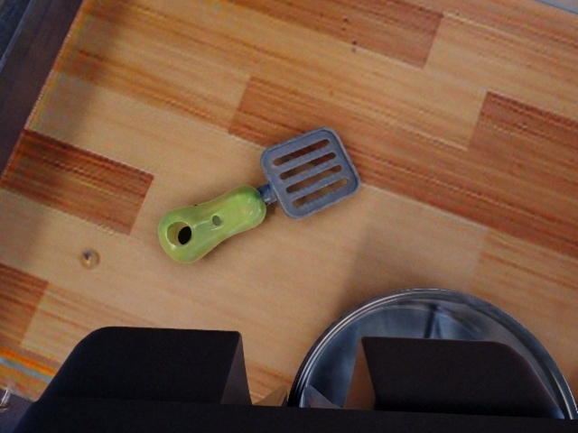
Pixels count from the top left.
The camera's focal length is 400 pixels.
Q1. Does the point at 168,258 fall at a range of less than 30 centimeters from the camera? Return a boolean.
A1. true

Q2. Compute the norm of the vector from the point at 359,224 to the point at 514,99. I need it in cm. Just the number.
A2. 9.3

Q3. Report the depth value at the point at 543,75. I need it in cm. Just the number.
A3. 18.8

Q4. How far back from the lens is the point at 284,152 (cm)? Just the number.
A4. 17.5

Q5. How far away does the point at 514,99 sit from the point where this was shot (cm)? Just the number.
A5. 18.7

